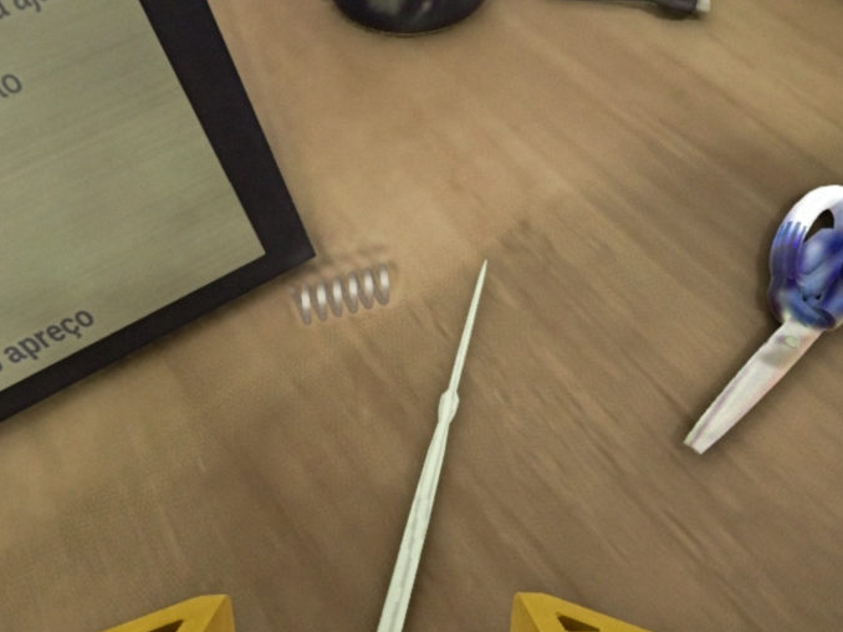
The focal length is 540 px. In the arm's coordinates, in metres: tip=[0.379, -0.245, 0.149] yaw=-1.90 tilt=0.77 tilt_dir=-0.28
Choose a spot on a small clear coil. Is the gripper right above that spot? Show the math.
Small clear coil: at (371, 286)
Going straight down, the gripper lands at: (387, 598)
Gap right in the image ≈ -0.004 m
Gap up in the image ≈ 0.097 m
Image right, in the arm's axes = (cos(yaw), sin(yaw)) = (cos(-1.90), sin(-1.90)) = (-0.323, -0.946)
Image up, in the arm's axes = (-sin(yaw), cos(yaw)) = (0.946, -0.323)
Move = gap right × image right + gap up × image up = -0.004 × (-0.323, -0.946) + 0.097 × (0.946, -0.323) = (0.093, -0.028) m
New position = tip + move = (0.379, -0.245) + (0.093, -0.028) = (0.472, -0.273) m
Distance to move = √(0.093² + (-0.028)²) = 0.097 m
Lined up (within 0.02 m)? 0.097 ≥ 0.02, so no
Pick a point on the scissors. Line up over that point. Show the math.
Scissors: at (836, 273)
Going straight down, the gripper lands at: (387, 598)
Gap right in the image ≈ 0.154 m
Gap up in the image ≈ 0.100 m
Image right, in the arm's axes = (cos(yaw), sin(yaw)) = (cos(-1.90), sin(-1.90)) = (-0.323, -0.946)
Image up, in the arm's axes = (-sin(yaw), cos(yaw)) = (0.946, -0.323)
Move = gap right × image right + gap up × image up = 0.154 × (-0.323, -0.946) + 0.100 × (0.946, -0.323) = (0.045, -0.178) m
New position = tip + move = (0.379, -0.245) + (0.045, -0.178) = (0.424, -0.423) m
Distance to move = √(0.045² + (-0.178)²) = 0.184 m
Lined up before the move (within 0.02 m)? 0.184 ≥ 0.02, so no
